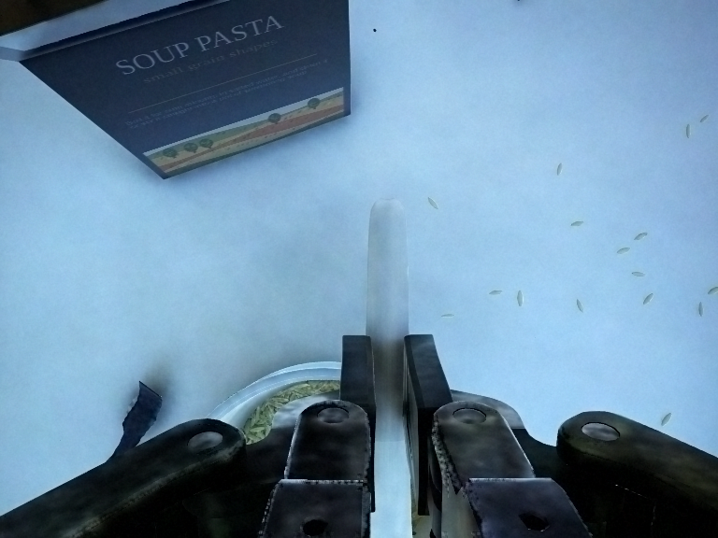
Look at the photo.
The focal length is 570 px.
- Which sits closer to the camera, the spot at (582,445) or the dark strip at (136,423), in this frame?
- Between the spot at (582,445) and the dark strip at (136,423), the one more in the foreground is the spot at (582,445).
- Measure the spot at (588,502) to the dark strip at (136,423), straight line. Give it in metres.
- The distance of the spot at (588,502) from the dark strip at (136,423) is about 0.256 meters.
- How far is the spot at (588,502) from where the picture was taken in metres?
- The z-distance from the camera to the spot at (588,502) is 0.081 meters.
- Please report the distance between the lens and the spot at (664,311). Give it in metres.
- Looking through the camera, the spot at (664,311) is about 0.297 meters away.
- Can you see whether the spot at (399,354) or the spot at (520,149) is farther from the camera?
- Ranking the spot at (399,354) and the spot at (520,149) by depth, the farther comes out as the spot at (520,149).
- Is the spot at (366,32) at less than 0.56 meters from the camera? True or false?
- True.
